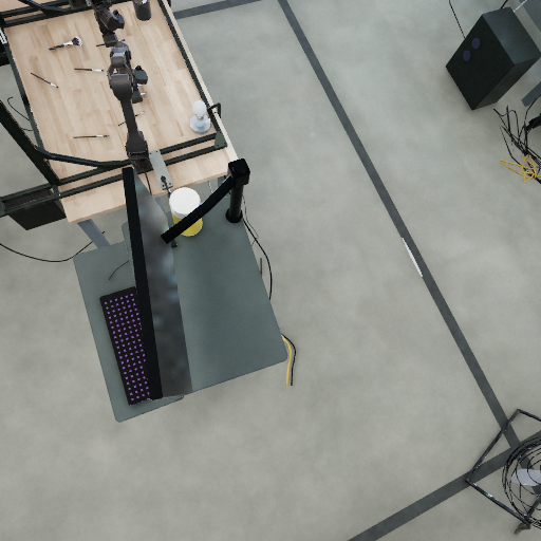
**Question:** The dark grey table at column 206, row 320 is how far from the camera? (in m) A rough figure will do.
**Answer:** 1.5 metres

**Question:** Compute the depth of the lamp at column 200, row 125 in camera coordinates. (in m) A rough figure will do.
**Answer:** 1.9 metres

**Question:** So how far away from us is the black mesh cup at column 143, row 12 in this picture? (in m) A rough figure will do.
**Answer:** 2.0 metres

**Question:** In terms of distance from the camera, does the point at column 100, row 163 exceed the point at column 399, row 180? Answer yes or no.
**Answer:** No

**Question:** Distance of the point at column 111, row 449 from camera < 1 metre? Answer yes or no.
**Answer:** No

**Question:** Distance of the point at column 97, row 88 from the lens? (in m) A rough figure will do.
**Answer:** 1.9 metres

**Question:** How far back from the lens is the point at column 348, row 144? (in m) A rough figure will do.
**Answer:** 2.9 metres

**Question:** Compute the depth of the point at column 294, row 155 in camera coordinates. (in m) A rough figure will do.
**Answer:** 2.8 metres

